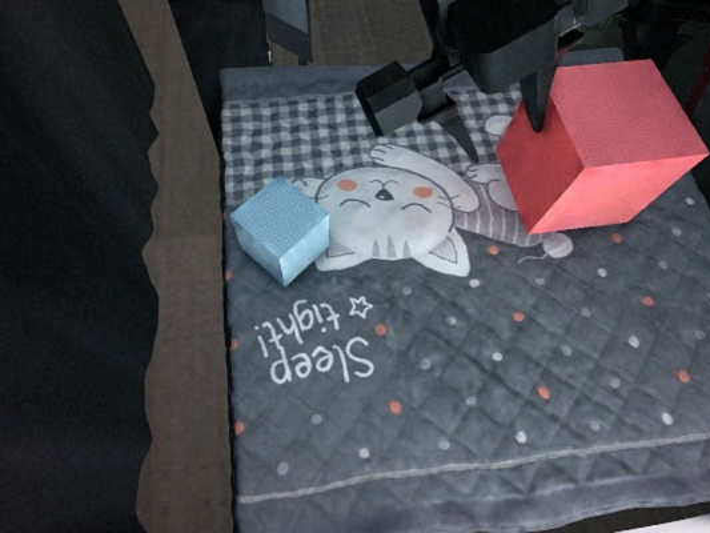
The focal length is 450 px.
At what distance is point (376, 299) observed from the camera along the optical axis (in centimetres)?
41.0

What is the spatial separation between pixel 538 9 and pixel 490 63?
0.119 feet

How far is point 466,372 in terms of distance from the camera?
1.267ft

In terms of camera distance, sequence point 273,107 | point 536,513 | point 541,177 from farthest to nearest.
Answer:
point 273,107
point 541,177
point 536,513

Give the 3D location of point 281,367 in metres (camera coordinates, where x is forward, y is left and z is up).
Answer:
(0.378, 0.063, -0.086)

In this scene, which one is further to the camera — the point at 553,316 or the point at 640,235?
the point at 640,235

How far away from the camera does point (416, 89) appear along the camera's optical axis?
0.31 meters

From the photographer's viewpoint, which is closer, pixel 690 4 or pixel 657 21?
pixel 690 4

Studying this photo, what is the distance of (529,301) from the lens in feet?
1.38

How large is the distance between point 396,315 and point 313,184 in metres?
0.16

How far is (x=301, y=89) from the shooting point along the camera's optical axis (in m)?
0.52

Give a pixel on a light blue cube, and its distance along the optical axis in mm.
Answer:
(285, 240), 361 mm

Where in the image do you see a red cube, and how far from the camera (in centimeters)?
[588,161], 32.8 centimeters

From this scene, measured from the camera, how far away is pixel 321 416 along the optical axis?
364mm

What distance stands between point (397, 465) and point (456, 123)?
0.888 feet

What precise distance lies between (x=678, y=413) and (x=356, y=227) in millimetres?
321

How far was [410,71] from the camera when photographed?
330 mm

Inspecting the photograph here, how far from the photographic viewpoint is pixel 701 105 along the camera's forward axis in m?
0.34

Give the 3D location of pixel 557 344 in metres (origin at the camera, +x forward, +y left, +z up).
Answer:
(0.402, -0.180, -0.069)
